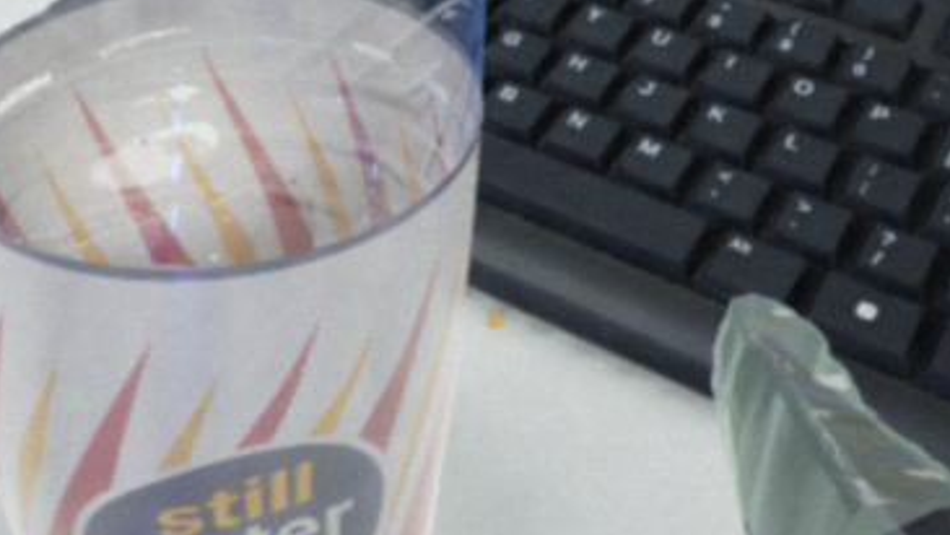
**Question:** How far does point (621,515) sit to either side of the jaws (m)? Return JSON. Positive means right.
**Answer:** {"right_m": 0.08}

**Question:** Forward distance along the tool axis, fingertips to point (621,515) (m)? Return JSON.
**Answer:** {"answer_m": 0.10}

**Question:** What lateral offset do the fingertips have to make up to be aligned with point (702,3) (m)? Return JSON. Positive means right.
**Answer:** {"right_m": 0.12}

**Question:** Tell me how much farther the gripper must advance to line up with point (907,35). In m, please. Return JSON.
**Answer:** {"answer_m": 0.22}

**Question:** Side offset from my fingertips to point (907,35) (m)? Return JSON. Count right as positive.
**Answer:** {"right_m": 0.17}

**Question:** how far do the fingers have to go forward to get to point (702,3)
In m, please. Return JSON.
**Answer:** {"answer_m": 0.24}

